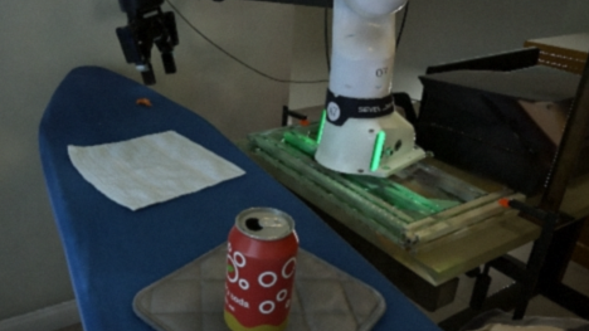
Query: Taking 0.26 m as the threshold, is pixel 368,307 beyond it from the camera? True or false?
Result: true
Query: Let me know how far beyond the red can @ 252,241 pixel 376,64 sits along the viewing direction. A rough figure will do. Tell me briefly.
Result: Pixel 376,64 sits 0.44 m further back.
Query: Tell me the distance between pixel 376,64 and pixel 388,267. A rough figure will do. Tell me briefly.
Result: About 0.35 m apart.
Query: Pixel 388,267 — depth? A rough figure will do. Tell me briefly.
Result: Pixel 388,267 sits about 0.86 m away.
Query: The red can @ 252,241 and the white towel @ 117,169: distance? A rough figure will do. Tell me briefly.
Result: That's roughly 0.44 m.
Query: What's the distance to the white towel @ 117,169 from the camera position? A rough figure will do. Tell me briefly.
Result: Approximately 0.77 m.
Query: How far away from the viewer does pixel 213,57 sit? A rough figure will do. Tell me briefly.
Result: About 1.59 m.
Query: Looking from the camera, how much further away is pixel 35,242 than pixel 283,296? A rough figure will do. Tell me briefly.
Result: Roughly 1.03 m farther from the camera.
